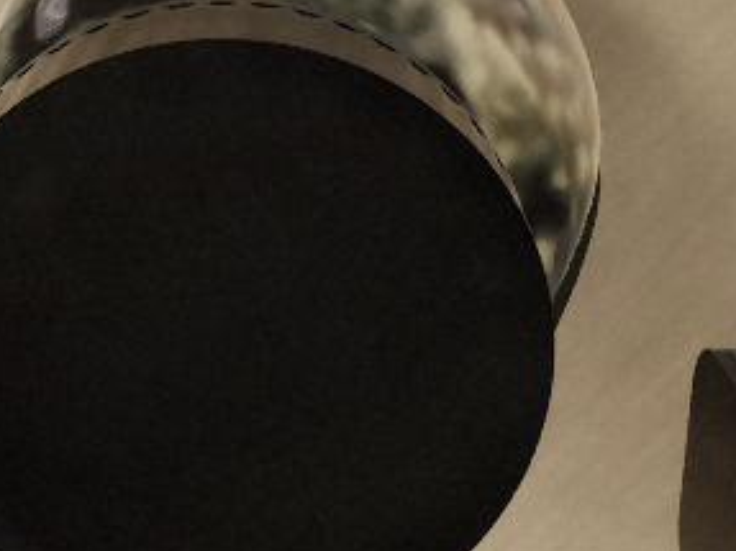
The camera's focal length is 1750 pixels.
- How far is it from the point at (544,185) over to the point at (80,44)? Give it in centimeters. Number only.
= 5.3
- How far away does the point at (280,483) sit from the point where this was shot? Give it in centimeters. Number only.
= 16.8
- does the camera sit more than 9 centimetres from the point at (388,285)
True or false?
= true
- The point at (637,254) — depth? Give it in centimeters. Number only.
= 26.5
